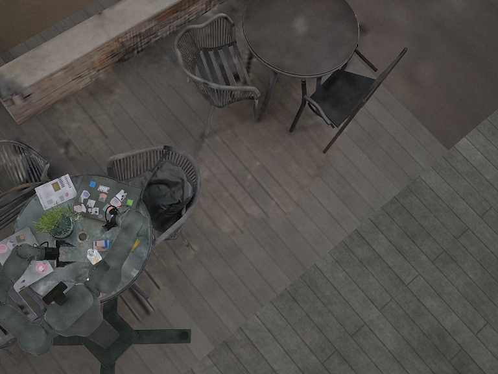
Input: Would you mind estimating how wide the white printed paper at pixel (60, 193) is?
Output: Around 0.7 feet
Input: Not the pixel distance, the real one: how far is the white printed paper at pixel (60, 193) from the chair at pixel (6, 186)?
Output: Around 1.6 feet
